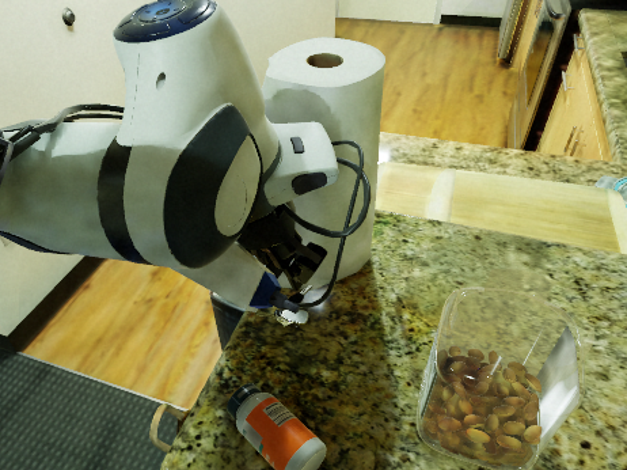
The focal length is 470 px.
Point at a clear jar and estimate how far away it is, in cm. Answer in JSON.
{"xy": [506, 355], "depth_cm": 51.4}
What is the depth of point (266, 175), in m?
0.388
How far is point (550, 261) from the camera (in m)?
0.671
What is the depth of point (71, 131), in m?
0.312
